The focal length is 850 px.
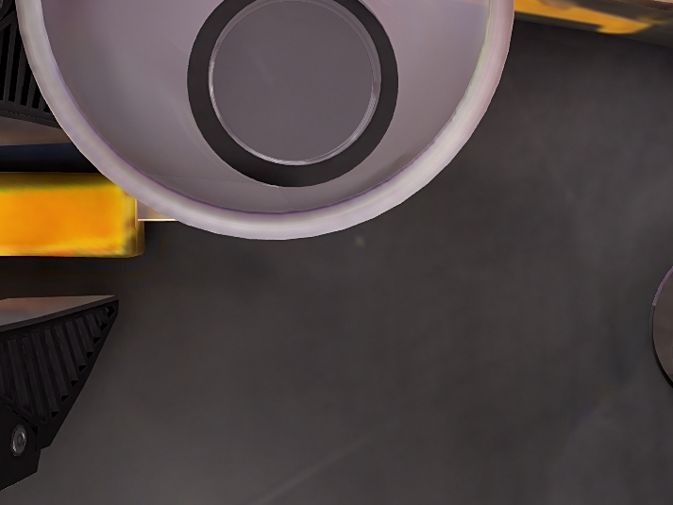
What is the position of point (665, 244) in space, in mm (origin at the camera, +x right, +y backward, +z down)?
(87, -220, -2)

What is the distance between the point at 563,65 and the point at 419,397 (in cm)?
9.4

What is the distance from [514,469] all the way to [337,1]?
13.0 centimetres

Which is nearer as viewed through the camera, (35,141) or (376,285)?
(35,141)

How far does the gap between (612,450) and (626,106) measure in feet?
0.300

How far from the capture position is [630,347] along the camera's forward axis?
8.73 inches

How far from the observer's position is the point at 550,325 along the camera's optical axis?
0.221 meters

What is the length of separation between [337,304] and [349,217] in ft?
0.336

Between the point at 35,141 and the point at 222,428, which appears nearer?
the point at 35,141

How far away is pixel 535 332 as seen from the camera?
8.70 inches

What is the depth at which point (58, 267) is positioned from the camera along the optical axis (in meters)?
0.218

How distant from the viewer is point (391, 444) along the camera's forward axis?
0.222 m

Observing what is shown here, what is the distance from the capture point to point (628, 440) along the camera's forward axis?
223mm

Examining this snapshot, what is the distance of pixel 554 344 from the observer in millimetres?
221

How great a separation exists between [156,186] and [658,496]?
0.561 feet

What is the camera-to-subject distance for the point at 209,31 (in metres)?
0.215

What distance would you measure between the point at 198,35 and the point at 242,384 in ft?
0.293

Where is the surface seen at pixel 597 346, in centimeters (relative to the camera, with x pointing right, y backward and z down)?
(6.9, -22.2, 2.5)

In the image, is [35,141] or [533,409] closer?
[35,141]

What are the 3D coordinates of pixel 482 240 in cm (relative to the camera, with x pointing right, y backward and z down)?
(3.8, -21.9, -0.3)

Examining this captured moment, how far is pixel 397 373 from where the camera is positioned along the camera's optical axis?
0.221m
